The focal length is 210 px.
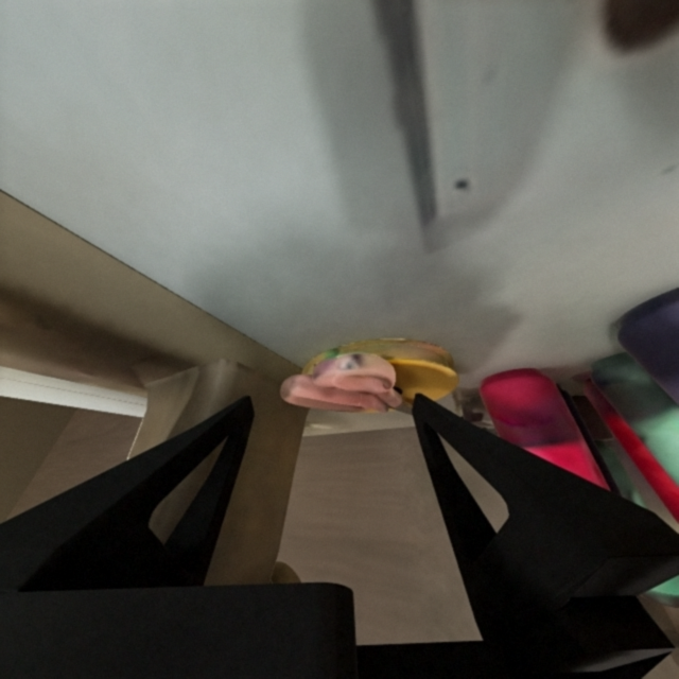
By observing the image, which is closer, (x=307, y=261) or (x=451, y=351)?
(x=307, y=261)

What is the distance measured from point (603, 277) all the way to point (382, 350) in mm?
96

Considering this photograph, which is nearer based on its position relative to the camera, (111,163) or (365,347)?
(111,163)

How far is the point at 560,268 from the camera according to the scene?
80mm

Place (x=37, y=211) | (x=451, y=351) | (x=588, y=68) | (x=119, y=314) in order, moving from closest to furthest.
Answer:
(x=588, y=68) < (x=37, y=211) < (x=119, y=314) < (x=451, y=351)

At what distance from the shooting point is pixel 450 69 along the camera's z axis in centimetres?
4.0

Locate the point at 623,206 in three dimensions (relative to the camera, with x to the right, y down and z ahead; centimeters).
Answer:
(8.4, -3.9, 6.1)

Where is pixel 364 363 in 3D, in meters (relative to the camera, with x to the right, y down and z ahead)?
(0.012, 0.011, 0.099)

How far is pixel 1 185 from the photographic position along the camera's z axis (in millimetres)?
54

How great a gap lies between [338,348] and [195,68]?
0.110 meters

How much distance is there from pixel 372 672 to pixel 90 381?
0.817 ft

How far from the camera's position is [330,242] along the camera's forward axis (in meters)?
0.069

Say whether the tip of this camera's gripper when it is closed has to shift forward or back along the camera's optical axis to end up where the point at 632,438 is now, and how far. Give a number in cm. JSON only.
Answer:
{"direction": "forward", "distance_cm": 3.9}

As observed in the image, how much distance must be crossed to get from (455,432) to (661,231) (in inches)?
3.72

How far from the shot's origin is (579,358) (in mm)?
147

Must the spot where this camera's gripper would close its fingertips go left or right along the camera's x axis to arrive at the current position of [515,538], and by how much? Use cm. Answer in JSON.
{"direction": "right", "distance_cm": 4.9}

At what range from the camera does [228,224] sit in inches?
2.51

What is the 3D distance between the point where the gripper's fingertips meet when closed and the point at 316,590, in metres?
0.083

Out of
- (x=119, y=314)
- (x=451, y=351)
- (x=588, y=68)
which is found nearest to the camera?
(x=588, y=68)

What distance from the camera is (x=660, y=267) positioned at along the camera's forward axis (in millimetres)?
80

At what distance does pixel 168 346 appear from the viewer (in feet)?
0.407

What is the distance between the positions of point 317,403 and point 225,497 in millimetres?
75

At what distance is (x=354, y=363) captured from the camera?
0.322 ft

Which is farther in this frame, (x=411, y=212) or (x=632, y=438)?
(x=632, y=438)

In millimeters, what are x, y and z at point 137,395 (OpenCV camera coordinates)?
(-198, 55, 202)

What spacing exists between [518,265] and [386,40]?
0.077m

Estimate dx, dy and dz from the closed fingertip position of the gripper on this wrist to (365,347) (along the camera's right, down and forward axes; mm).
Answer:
(19, -30, 10)
